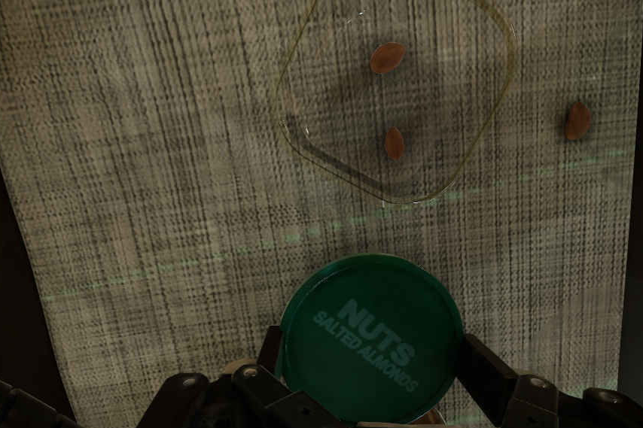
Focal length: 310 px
### Measure how far the almond seen at (385, 60) is from the gripper's fingertips. Give it in centimeters. No need to be exact. Just the number.
14

